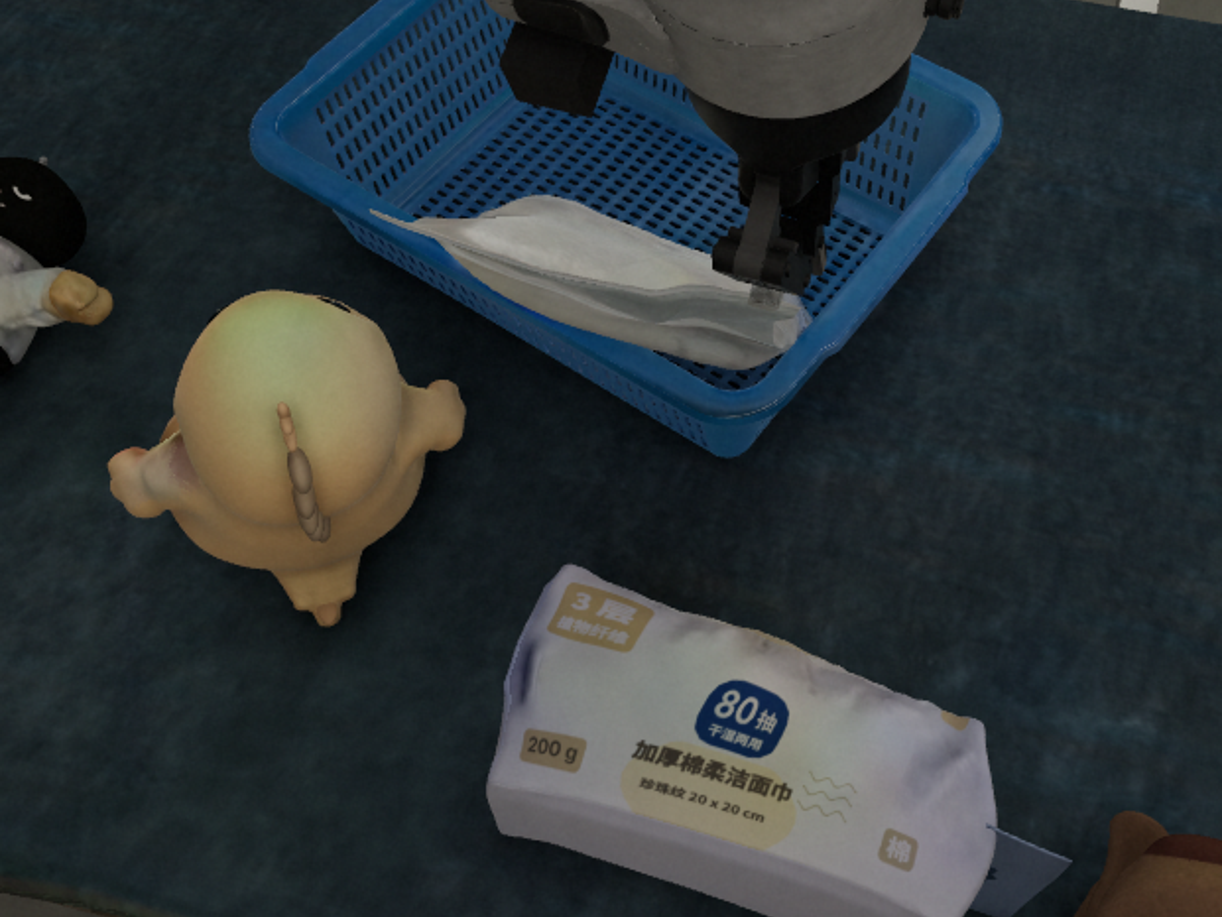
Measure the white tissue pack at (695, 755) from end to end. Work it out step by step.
Actual size ~ 23.4 cm
Endpoints: (504, 686), (1049, 883)
Size in pixels = sqrt((1049 - 504)**2 + (883 - 686)**2) = 580 px
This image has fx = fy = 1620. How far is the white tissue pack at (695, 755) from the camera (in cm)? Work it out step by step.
Depth = focal length * actual size / size in pixels = 1620 * 23.4 / 580 = 65.4 cm
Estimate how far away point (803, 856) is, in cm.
61.6
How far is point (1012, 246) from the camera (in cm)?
96.3
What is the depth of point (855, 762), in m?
0.641
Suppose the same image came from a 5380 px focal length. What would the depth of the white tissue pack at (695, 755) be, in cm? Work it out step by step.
Depth = focal length * actual size / size in pixels = 5380 * 23.4 / 580 = 217.1 cm
